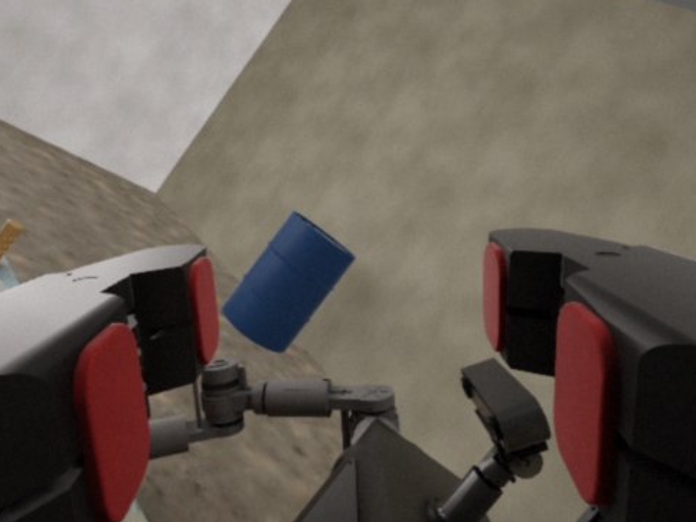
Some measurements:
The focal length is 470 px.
### Tell me the distance between the camera and pixel (630, 276). Measure in inches.
3.9

### Need depth of pixel (157, 453) from the camera. Measure in inches.
35.6

### How far back from the lens is pixel (623, 349), in inches?
2.9

### Guess how far pixel (636, 463) is from the lens. Measure in inches.
2.9

### How far from pixel (94, 365) is pixel (636, 463), in inches?
3.5

### depth of pixel (110, 486)
Measure in inches.
3.3

### Please report the distance between the lens and pixel (103, 397). Measure in inches.
3.3

### What's the length of the vector from pixel (623, 349) to pixel (157, 453), in inches?
39.0

